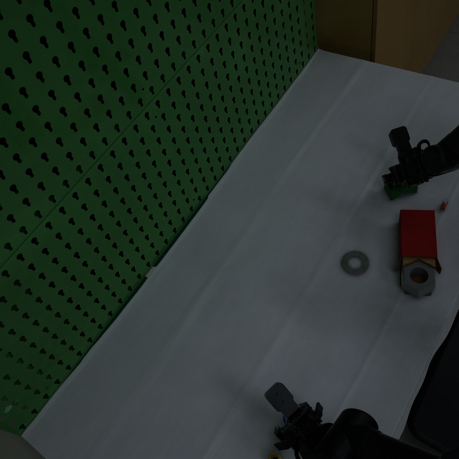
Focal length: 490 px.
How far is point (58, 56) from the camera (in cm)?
104.0
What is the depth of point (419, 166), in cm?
131.8
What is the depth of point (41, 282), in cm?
125.0
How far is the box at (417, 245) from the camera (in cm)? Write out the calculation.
Actual span ≈ 10.4 cm
Edges: (399, 248), (436, 243)
Span in pixels = √((436 − 399)² + (248 − 243)²) = 37 px
Distance from the camera = focal length × actual span / span in pixels = 490 × 10.4 / 37 = 137.7 cm
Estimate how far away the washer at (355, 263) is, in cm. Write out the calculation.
Actual span ≈ 8.2 cm
Edges: (341, 263), (368, 263)
Span in pixels = 368 − 341 = 27 px
Distance from the camera = focal length × actual span / span in pixels = 490 × 8.2 / 27 = 148.8 cm
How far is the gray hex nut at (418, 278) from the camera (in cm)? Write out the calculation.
Actual span ≈ 10.8 cm
Edges: (418, 260), (418, 297)
Span in pixels = 297 − 260 = 37 px
Distance from the camera = focal length × actual span / span in pixels = 490 × 10.8 / 37 = 143.0 cm
